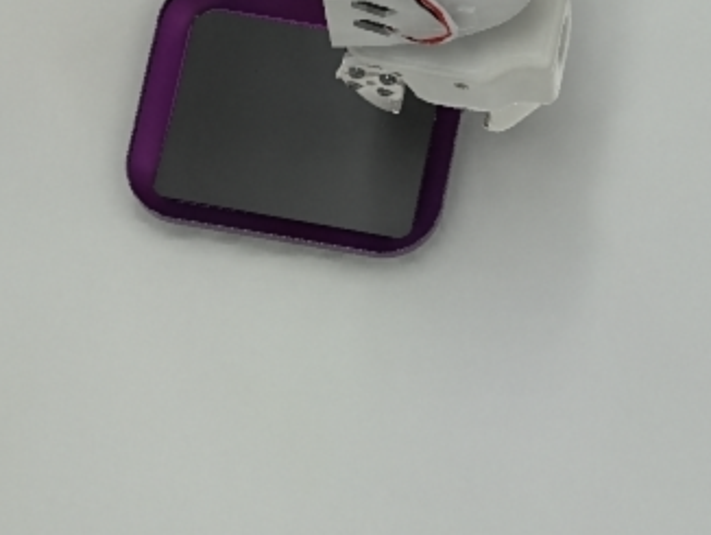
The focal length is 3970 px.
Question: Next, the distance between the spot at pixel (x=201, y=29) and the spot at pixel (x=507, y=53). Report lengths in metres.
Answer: 0.16 m

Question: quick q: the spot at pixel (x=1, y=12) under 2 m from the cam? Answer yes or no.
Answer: yes

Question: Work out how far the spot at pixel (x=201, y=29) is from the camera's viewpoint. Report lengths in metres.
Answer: 1.33 m

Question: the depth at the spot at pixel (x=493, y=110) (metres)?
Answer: 1.23 m

